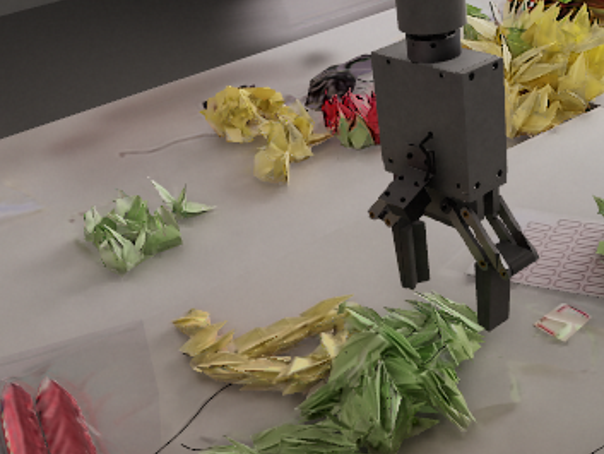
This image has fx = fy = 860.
Query: distance camera the spot at pixel (389,86)
Result: 23.8 inches.
Query: Estimate depth: the spot at pixel (360,141).
Result: 41.0 inches.
Query: What's the depth of the spot at pixel (279,179) in this frame?
Result: 39.5 inches.
Query: Tell me which of the spot at pixel (485,19) and the spot at pixel (586,271) sits nearer to the lens.
Result: The spot at pixel (586,271).
